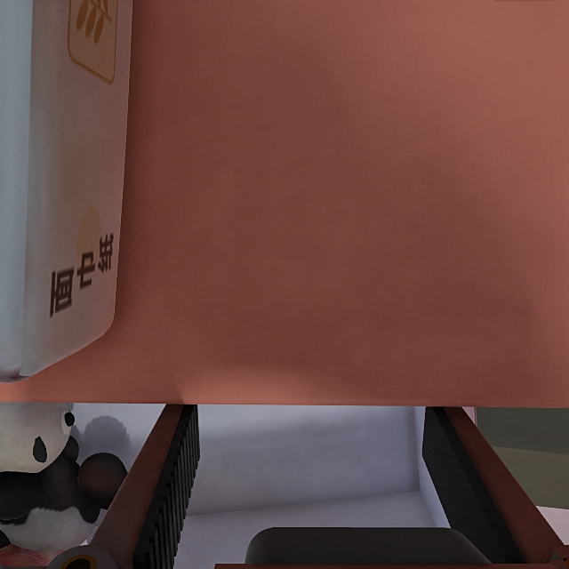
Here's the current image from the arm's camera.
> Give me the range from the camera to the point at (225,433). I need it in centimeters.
Depth: 34.6 centimeters.
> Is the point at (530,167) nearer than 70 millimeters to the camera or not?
no
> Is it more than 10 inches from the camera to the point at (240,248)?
no
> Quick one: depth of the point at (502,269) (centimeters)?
About 14.7 centimeters from the camera.
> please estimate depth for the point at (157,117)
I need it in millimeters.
The depth is 144 millimeters.
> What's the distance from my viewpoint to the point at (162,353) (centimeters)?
I'd say 15.2 centimeters.
